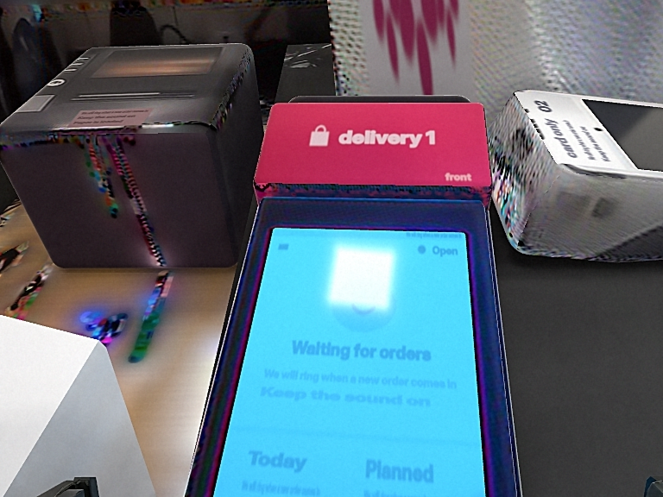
the black receipt printer at [142, 130] in-plane gripper correction (inches) ... 5 left and 1 up
Euclidean distance to the spot at [211, 127] from fingertips (inches) ... 11
the spot at [400, 145] left-right relation to gripper ... right
measured fingertip distance to the spot at [616, 487] (inches) ... 4
